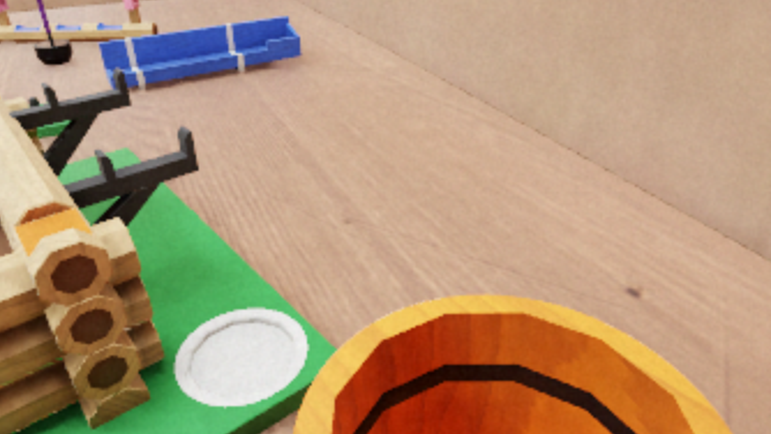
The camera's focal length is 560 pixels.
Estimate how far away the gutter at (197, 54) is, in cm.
52.6
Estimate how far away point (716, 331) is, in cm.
23.7
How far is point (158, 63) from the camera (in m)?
0.534
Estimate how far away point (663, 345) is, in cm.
23.1
